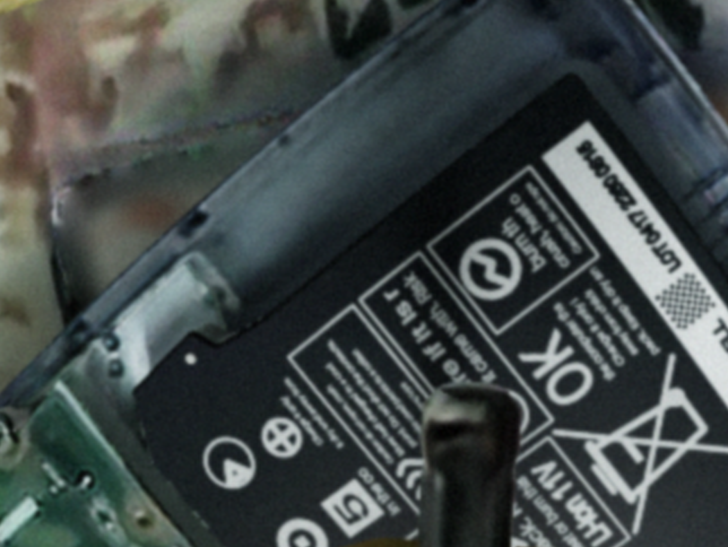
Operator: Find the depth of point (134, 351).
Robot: About 14 centimeters
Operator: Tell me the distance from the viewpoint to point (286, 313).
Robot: About 13 centimeters
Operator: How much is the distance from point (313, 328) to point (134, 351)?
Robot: About 3 centimeters
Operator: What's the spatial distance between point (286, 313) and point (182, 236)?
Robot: About 2 centimeters
